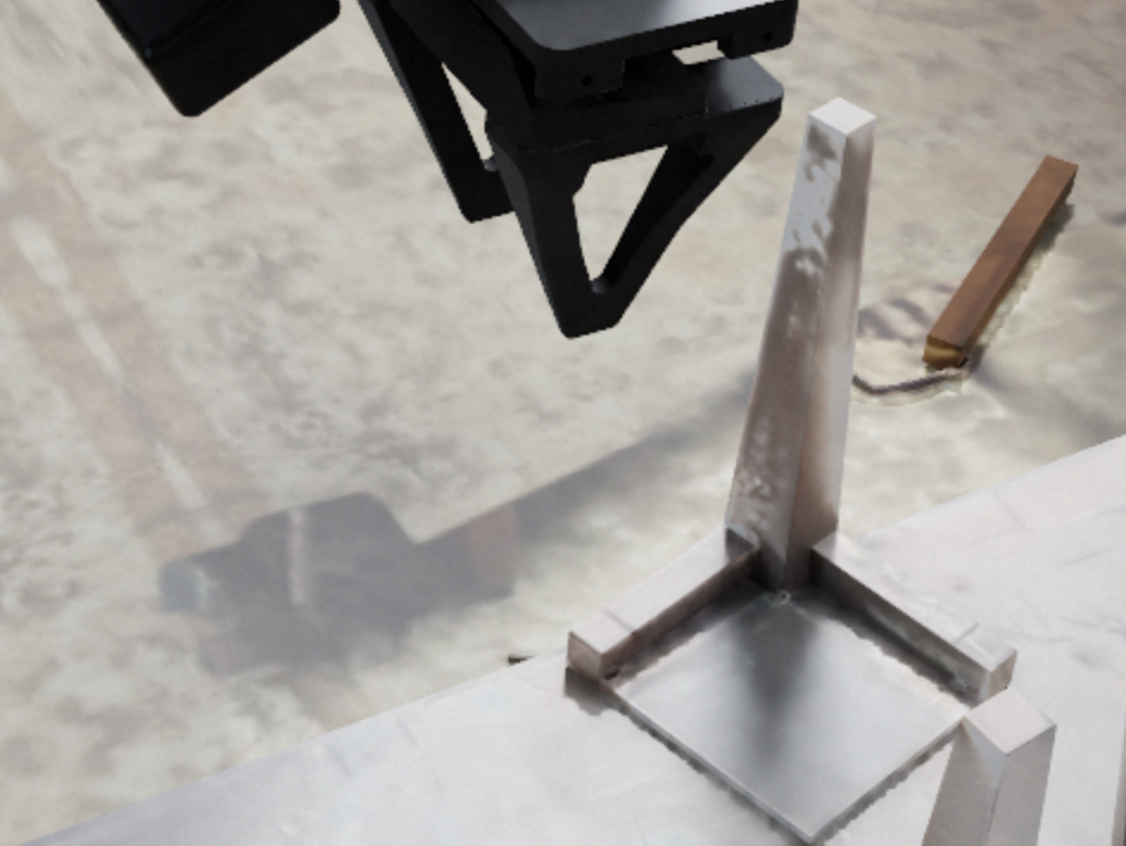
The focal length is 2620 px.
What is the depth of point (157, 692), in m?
2.032
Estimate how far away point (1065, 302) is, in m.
2.467
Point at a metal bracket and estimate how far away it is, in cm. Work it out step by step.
Pixel: (994, 764)
Edges: (948, 763), (1047, 779)
Apparent span = √((1047 − 948)² + (779 − 763)²) = 100 px
Real span ≈ 2.4 cm
Distance from the camera = focal length × real span / apparent span = 2620 × 2.4 / 100 = 62.9 cm
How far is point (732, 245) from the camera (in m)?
2.524
